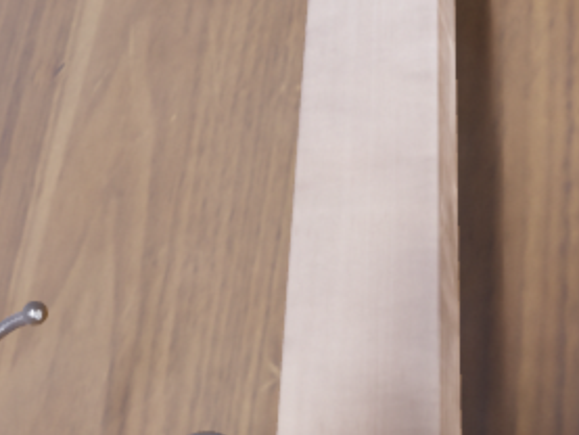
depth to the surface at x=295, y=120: 0.30 m
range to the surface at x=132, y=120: 0.32 m
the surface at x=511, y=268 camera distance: 0.25 m
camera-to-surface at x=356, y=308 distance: 0.18 m
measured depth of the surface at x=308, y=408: 0.17 m
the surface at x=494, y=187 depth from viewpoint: 0.26 m
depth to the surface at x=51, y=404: 0.30 m
